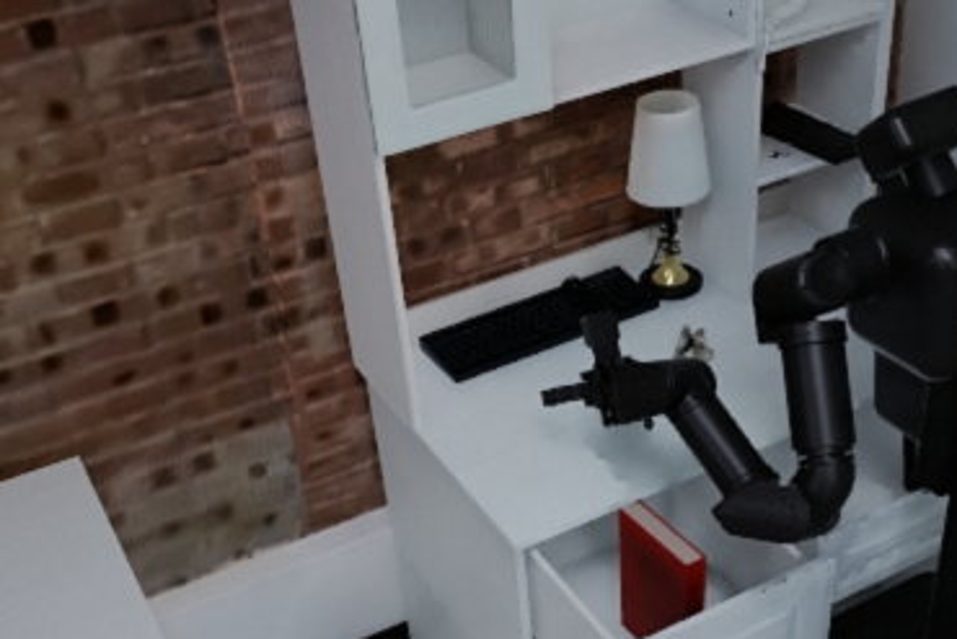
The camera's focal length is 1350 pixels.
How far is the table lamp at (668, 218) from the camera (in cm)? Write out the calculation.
Physical size ≈ 38.8 cm
Endpoints: (668, 91), (668, 299)
Apparent size = 299 − 91 = 208 px
Distance = focal length × physical size / apparent size = 1350 × 38.8 / 208 = 251.8 cm
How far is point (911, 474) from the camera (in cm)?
234.2
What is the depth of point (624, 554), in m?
2.151
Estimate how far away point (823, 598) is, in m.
2.088
